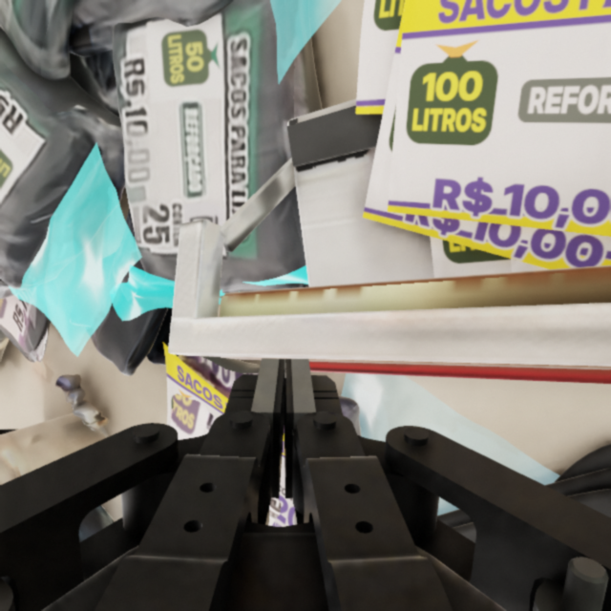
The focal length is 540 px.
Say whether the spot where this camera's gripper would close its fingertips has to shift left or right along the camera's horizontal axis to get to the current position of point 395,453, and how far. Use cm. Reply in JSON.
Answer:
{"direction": "right", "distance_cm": 2.3}

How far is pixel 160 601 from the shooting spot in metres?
0.058

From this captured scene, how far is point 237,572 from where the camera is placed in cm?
7.4

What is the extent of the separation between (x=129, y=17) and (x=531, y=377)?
311 millimetres

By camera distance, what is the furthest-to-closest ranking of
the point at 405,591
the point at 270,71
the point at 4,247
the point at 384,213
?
the point at 4,247, the point at 270,71, the point at 384,213, the point at 405,591

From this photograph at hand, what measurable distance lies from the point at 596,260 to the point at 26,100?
1.117ft

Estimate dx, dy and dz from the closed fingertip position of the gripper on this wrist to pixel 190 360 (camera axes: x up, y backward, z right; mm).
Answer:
(-14, -241, -78)

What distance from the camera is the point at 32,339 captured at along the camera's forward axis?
0.484 meters

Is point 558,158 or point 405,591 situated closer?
point 405,591

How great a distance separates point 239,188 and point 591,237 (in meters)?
0.197

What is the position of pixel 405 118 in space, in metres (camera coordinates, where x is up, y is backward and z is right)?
(0.078, -0.223, 0.041)

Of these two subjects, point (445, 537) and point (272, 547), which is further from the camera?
point (445, 537)

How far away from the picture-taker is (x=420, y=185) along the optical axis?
0.225 m

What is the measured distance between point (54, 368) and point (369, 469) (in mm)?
560

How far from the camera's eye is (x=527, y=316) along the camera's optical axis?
0.478 feet

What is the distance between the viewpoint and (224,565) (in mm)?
65

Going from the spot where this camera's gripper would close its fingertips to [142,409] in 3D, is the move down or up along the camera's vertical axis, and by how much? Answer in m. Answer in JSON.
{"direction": "down", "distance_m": 0.069}

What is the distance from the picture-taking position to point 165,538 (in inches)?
2.80

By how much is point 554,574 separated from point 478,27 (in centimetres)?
18.9

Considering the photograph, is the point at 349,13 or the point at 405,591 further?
the point at 349,13

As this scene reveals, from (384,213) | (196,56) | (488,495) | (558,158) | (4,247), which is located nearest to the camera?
(488,495)

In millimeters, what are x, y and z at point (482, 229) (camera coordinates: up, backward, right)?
(30, -215, 71)

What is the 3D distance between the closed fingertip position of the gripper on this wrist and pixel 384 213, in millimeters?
118

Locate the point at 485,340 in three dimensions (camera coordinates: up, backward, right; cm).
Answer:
(-1.0, -15.2, 5.1)

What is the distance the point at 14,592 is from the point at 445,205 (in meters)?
0.191

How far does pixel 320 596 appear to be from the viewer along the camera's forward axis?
0.070 metres

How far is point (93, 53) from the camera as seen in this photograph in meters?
0.369
